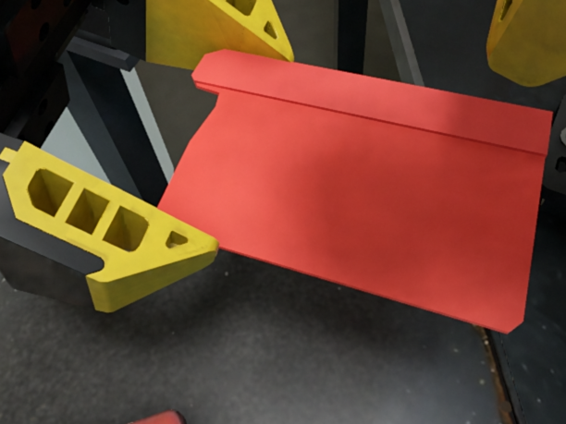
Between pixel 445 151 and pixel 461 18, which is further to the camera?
pixel 461 18

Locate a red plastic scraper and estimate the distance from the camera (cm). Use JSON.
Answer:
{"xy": [362, 218], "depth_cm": 18.2}

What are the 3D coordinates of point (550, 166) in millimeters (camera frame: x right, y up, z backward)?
(137, 24, -322)

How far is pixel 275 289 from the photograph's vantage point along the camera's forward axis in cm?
32.7

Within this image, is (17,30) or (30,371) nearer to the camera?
(17,30)

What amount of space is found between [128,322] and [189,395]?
0.168 feet

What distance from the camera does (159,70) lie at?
1601 millimetres

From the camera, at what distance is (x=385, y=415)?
0.295m

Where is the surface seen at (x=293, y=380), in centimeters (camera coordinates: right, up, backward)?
(0.5, -8.1, -30.5)

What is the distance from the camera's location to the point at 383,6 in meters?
0.453

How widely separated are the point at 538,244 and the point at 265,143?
0.197 meters

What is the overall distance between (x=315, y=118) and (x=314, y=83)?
14 mm

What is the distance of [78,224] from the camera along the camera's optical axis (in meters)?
0.169

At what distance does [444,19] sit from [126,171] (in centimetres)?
35.0

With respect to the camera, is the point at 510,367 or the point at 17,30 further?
the point at 510,367

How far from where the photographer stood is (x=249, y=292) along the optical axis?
1.074 ft

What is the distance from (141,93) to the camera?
1.171 meters

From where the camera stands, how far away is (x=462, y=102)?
19.6cm
